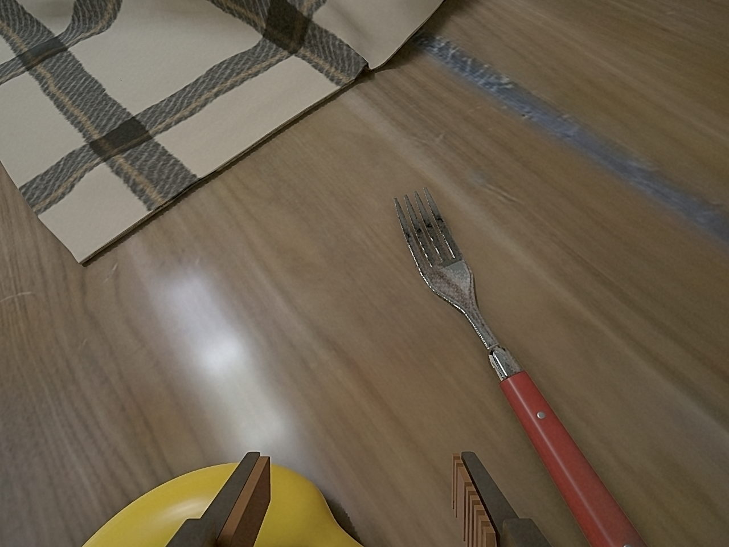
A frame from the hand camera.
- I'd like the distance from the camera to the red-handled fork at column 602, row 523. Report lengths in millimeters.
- Approximately 153 mm
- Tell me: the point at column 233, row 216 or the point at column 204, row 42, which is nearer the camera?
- The point at column 233, row 216
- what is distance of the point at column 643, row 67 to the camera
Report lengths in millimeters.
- Approximately 292 mm
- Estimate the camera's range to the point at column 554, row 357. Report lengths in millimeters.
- Approximately 201 mm
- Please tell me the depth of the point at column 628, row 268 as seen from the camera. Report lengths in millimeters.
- Approximately 219 mm
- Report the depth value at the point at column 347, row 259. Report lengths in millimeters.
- Approximately 243 mm
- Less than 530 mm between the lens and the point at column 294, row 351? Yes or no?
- Yes
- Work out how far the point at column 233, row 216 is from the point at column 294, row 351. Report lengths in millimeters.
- Approximately 102 mm
